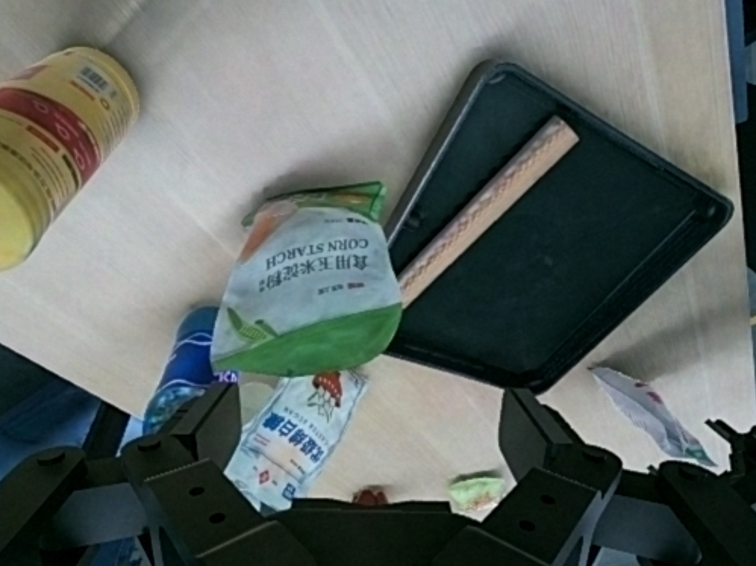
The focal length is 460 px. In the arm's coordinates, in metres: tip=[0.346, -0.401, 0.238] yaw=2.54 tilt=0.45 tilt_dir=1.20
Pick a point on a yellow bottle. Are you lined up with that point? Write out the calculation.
Yellow bottle: at (32, 139)
Going straight down, the gripper lands at: (336, 125)
Error right in the image ≈ -0.148 m
Error up in the image ≈ 0.041 m (measured parallel to the ground, though from here the point appears below the landing spot)
Image right, in the arm's axes = (cos(yaw), sin(yaw)) = (cos(2.54), sin(2.54)) = (-0.824, 0.566)
Image up, in the arm's axes = (-sin(yaw), cos(yaw)) = (-0.566, -0.824)
Move = error right × image right + error up × image up = -0.148 × (-0.824, 0.566) + 0.041 × (-0.566, -0.824) = (0.099, -0.118) m
New position = tip + move = (0.346, -0.401) + (0.099, -0.118) = (0.445, -0.519) m
Length of the move = √(0.099² + (-0.118)²) = 0.154 m
Lined up (within 0.02 m)? 0.154 ≥ 0.02, so no
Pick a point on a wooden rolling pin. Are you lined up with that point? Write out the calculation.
Wooden rolling pin: at (449, 241)
Going straight down, the gripper lands at: (336, 125)
Error right in the image ≈ 0.097 m
Error up in the image ≈ -0.090 m
Image right, in the arm's axes = (cos(yaw), sin(yaw)) = (cos(2.54), sin(2.54)) = (-0.824, 0.566)
Image up, in the arm's axes = (-sin(yaw), cos(yaw)) = (-0.566, -0.824)
Move = error right × image right + error up × image up = 0.097 × (-0.824, 0.566) + (-0.090) × (-0.566, -0.824) = (-0.029, 0.129) m
New position = tip + move = (0.346, -0.401) + (-0.029, 0.129) = (0.317, -0.272) m
Length of the move = √((-0.029)² + 0.129²) = 0.132 m
Lined up (within 0.02 m)? 0.132 ≥ 0.02, so no
